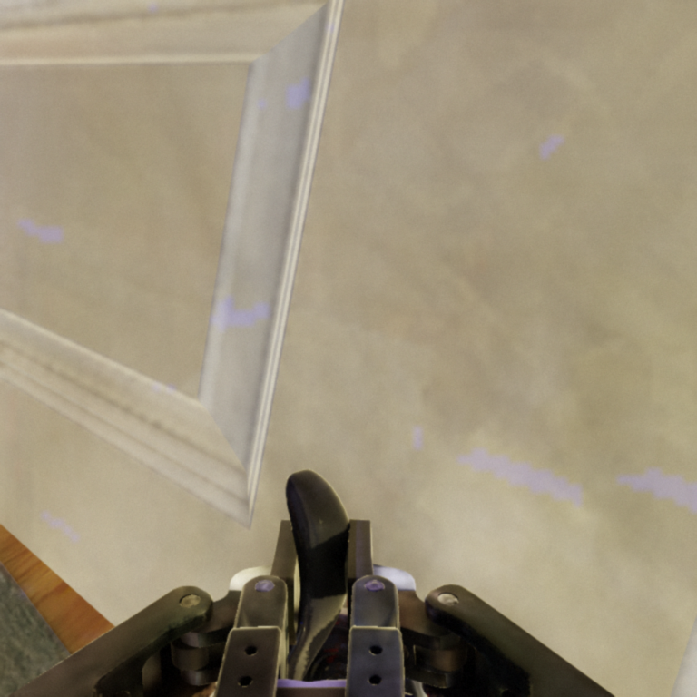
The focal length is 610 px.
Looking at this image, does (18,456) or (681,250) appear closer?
(681,250)

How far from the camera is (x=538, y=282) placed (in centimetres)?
19.8

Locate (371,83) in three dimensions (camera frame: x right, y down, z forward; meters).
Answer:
(0.009, -0.103, 0.234)

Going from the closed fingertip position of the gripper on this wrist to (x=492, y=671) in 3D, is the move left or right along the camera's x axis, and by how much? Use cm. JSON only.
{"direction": "right", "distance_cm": 4.0}

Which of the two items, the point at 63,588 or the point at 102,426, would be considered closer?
the point at 102,426

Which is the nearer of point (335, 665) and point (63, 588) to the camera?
point (335, 665)

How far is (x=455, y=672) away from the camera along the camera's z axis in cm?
15.4

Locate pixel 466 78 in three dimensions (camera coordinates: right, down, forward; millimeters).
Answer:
(41, -94, 211)

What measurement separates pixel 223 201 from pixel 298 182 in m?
0.039

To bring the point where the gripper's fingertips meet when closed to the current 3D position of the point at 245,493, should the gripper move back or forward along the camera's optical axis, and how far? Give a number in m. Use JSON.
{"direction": "forward", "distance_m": 0.083}

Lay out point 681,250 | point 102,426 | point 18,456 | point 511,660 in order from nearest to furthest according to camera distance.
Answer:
1. point 511,660
2. point 681,250
3. point 102,426
4. point 18,456

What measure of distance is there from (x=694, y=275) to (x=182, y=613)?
0.166 meters

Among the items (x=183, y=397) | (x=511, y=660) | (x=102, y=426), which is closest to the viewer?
(x=511, y=660)

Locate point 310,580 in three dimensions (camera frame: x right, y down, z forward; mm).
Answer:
(-11, 70, 183)

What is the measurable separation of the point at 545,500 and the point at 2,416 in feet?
1.230

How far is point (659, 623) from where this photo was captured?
0.180m

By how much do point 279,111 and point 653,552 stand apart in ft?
0.742

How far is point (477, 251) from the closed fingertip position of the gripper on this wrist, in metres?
0.114

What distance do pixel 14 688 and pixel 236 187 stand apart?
130.1cm

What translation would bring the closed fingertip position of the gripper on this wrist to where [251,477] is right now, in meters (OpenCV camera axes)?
(-0.038, -0.006, 0.079)

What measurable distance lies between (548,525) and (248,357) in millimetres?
155

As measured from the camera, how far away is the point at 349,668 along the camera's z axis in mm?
126

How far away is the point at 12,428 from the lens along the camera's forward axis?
0.410 meters

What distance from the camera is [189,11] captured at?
1.021 feet

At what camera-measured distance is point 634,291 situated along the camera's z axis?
0.182m

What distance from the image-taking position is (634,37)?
0.180 metres

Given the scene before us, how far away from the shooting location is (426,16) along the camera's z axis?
0.220 meters
